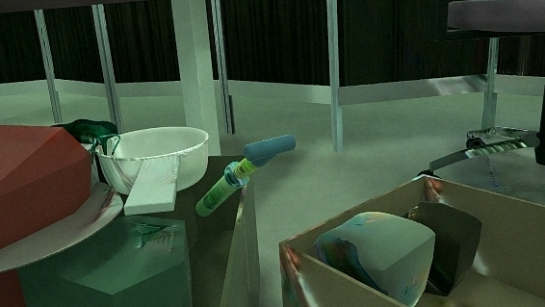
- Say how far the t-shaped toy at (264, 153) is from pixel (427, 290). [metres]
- 0.335 metres.
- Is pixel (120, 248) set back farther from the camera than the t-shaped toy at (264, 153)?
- Yes.
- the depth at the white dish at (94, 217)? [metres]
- 0.621 metres.
